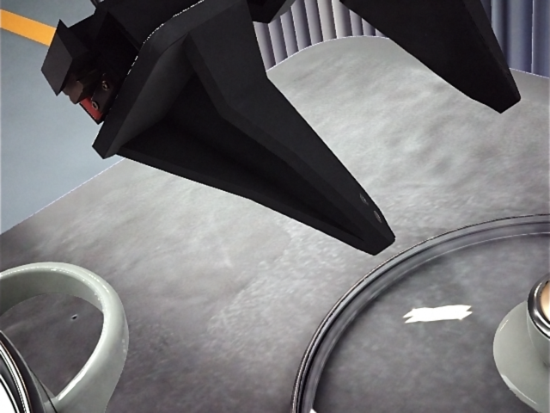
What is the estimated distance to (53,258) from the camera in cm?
46.4

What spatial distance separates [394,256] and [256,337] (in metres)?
0.08

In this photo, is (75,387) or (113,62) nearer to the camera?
(113,62)

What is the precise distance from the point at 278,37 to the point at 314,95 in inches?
50.41

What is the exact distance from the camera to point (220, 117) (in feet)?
0.71

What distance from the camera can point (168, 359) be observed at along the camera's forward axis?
14.98 inches

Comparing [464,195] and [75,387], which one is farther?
[464,195]

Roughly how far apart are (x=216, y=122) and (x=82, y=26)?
0.148 ft

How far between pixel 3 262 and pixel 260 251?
0.525ft

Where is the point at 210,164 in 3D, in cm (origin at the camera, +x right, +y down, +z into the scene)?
(-1.9, -1.2, 22.1)

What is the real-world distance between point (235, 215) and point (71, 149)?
1757 millimetres

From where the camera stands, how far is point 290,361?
0.36m

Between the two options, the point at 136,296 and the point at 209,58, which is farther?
the point at 136,296

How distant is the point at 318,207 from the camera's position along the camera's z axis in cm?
21.8

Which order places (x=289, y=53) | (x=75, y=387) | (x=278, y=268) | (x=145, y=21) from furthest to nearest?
(x=289, y=53) → (x=278, y=268) → (x=75, y=387) → (x=145, y=21)

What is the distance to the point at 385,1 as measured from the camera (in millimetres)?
276

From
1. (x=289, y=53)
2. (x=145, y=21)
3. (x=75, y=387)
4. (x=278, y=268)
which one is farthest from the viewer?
(x=289, y=53)

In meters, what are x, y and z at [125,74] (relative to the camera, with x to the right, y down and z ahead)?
(-0.036, -0.032, 0.187)

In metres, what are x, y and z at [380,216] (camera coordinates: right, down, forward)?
(0.028, 0.003, 0.210)

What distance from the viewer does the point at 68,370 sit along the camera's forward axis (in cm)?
38.7

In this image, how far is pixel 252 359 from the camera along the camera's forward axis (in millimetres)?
371

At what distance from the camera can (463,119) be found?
50.5 centimetres

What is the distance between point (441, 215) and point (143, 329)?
0.17m
